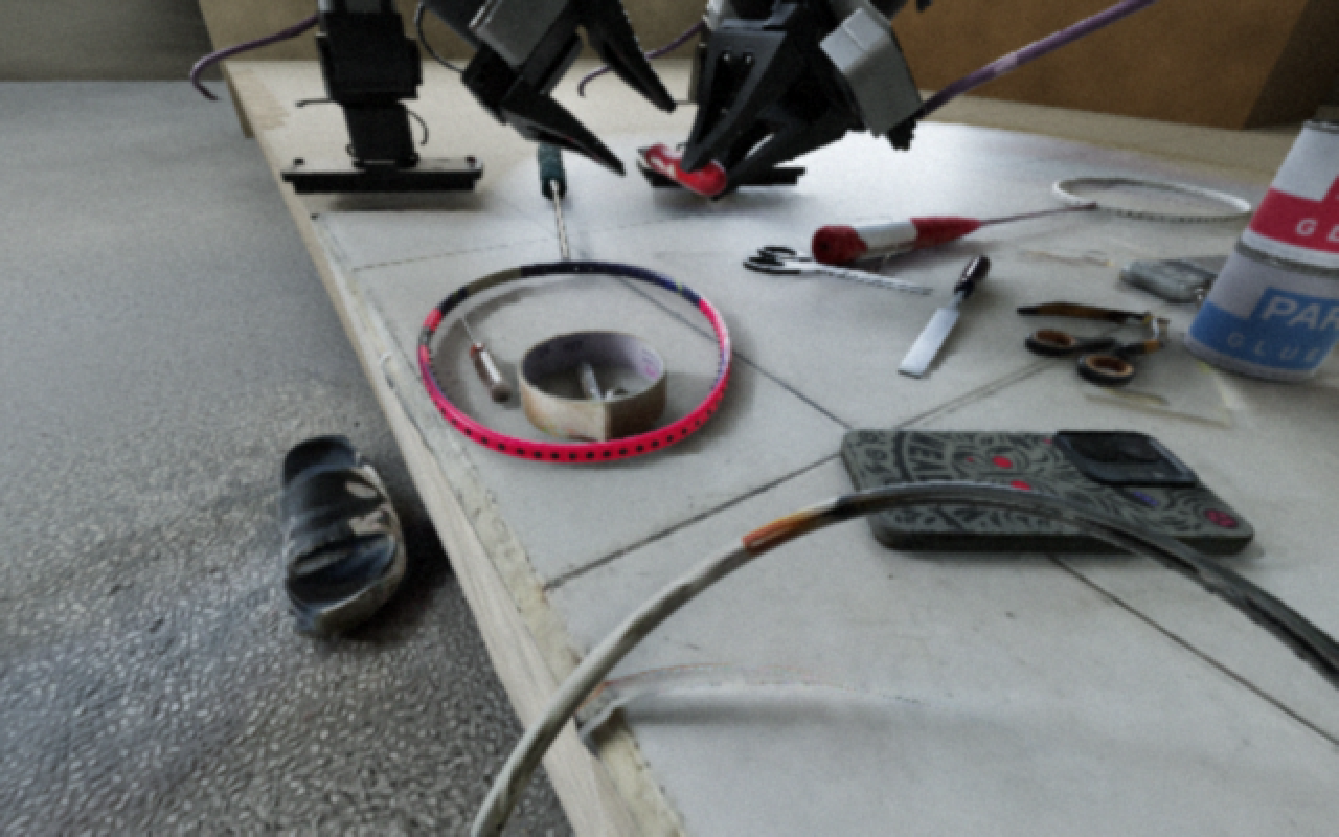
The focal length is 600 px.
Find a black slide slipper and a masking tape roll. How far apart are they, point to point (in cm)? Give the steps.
Black slide slipper: at (323, 563), depth ≈ 63.0 cm
Masking tape roll: at (559, 352), depth ≈ 36.2 cm
Gap across the image ≈ 35.5 cm
Depth gap = 63.0 - 36.2 = 26.8 cm
Straight-line distance = √(gap across the image² + depth gap²) = √(35.5² + 26.8²) = 44.5 cm
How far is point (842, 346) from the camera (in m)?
0.411
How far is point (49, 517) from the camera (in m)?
0.689
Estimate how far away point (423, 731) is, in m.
0.522
